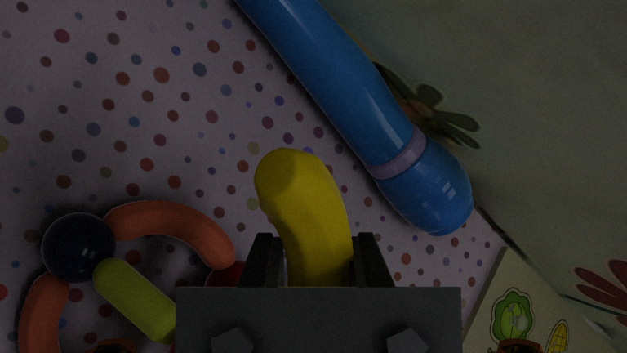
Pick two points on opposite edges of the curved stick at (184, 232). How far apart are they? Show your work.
Actual size: about 7.1 cm
Endpoints: (108, 210), (234, 247)
Size in the image = sqrt((234 - 108)^2 + (247 - 210)^2) = 131 px
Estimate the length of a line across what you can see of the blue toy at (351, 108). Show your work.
Actual size: about 4.0 cm
Endpoints: (333, 125), (384, 81)
Size in the image = sqrt((384 - 333)^2 + (125 - 81)^2) = 67 px
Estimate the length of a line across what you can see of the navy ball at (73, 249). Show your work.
Actual size: about 3.4 cm
Endpoints: (52, 273), (102, 219)
Size in the image = sqrt((102 - 52)^2 + (273 - 219)^2) = 74 px
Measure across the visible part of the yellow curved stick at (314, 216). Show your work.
Actual size: about 1.8 cm
Endpoints: (276, 229), (344, 206)
Size in the image = sqrt((344 - 276)^2 + (229 - 206)^2) = 72 px
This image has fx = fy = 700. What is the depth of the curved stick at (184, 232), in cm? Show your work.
Depth = focal length * actual size / size in the image = 700 * 7.1 / 131 = 37.9 cm
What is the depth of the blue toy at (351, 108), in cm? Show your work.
Depth = focal length * actual size / size in the image = 700 * 4.0 / 67 = 41.8 cm
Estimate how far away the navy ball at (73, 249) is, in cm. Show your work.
Depth = focal length * actual size / size in the image = 700 * 3.4 / 74 = 32.2 cm
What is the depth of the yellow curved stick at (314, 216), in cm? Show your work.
Depth = focal length * actual size / size in the image = 700 * 1.8 / 72 = 17.5 cm
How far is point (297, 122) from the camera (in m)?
0.433
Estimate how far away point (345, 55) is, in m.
0.404
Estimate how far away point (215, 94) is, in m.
0.401
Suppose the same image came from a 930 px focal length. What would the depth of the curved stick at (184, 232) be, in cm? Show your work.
Depth = focal length * actual size / size in the image = 930 * 7.1 / 131 = 50.4 cm
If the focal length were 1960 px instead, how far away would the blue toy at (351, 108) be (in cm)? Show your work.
Depth = focal length * actual size / size in the image = 1960 * 4.0 / 67 = 117.0 cm
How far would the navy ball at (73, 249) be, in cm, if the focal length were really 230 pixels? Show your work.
Depth = focal length * actual size / size in the image = 230 * 3.4 / 74 = 10.6 cm
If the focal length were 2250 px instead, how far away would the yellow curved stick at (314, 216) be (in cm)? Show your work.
Depth = focal length * actual size / size in the image = 2250 * 1.8 / 72 = 56.2 cm
